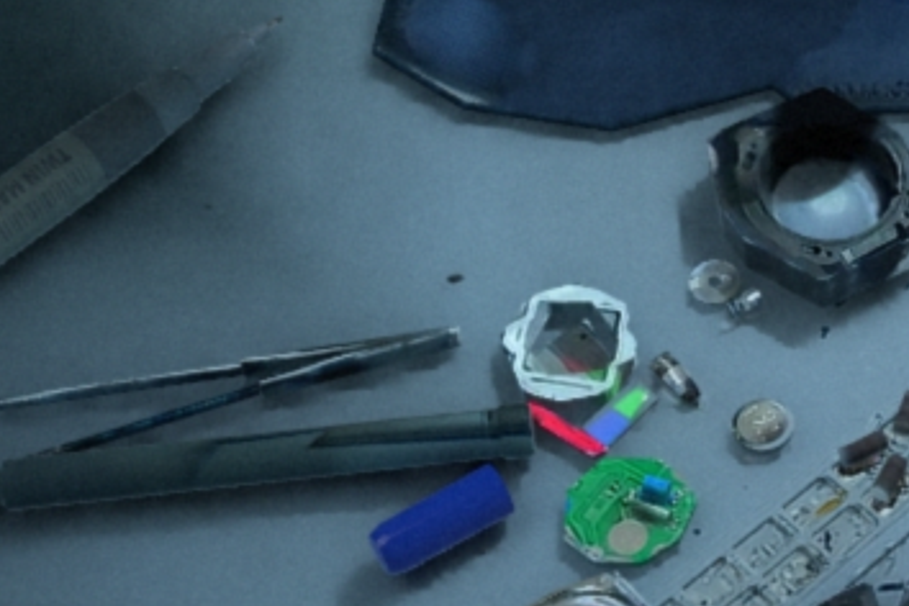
will need to grip the green circuit board at (650,512), how wide is it
(in m) Leave out the unit.
0.026
